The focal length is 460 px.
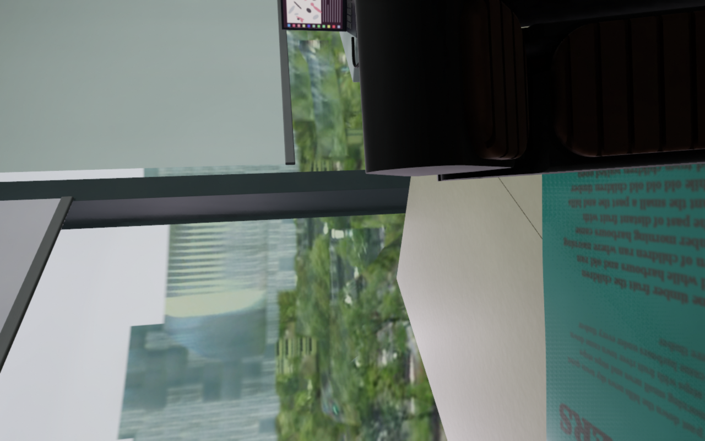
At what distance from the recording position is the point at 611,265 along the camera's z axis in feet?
0.658

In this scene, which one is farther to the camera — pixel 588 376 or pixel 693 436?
pixel 588 376

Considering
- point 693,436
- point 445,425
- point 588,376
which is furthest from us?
point 445,425

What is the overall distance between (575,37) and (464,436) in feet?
1.887

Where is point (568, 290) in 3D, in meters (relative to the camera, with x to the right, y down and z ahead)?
(0.109, 0.036, 0.232)

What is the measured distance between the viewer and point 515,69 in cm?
5.4

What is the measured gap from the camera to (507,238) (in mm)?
417

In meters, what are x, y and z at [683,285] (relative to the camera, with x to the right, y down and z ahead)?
(0.120, 0.024, 0.165)

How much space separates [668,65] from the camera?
0.194 feet

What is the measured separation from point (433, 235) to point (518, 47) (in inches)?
22.86

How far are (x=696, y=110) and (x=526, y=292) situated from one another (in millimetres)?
352

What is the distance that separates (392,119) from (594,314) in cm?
20.7

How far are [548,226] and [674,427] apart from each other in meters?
0.106

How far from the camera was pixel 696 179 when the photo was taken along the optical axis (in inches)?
6.19

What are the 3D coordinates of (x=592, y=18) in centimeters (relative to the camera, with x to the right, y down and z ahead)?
(3.3, -2.8, 6.3)

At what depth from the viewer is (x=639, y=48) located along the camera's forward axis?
0.195 feet

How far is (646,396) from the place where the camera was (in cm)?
18.4

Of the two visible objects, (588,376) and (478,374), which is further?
(478,374)

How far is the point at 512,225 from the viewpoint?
15.99 inches

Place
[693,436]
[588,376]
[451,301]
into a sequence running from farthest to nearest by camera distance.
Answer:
1. [451,301]
2. [588,376]
3. [693,436]

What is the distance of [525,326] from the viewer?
1.285 feet

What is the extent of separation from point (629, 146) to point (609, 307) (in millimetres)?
169
